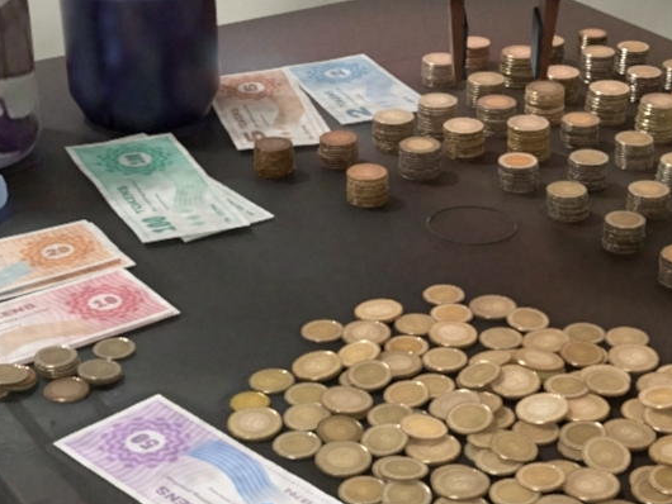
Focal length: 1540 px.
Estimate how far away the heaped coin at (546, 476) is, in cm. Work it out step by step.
Actual size ≈ 2.4 cm
Edges: (516, 480), (565, 474)
Apparent size = √((565 − 516)² + (480 − 474)²) = 49 px
Distance = focal length × actual size / apparent size = 1540 × 2.4 / 49 = 75.4 cm
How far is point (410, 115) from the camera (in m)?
1.079
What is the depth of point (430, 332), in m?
0.852
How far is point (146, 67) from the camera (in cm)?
107.5
